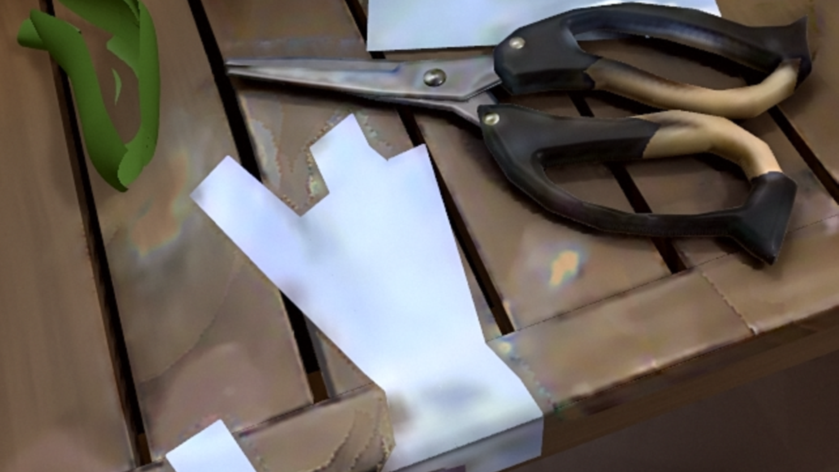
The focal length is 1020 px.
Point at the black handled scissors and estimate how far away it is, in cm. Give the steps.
Location: (465, 85)
Opposite edges: (224, 71), (753, 135)
Size in pixels = √((753 - 224)² + (135 - 71)²) = 533 px
Physical size ≈ 16.7 cm
Depth = focal length · physical size / size in pixels = 1020 · 16.7 / 533 = 32.0 cm
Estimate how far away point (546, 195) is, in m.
0.296
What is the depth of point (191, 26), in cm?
36.6
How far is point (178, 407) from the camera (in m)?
0.284
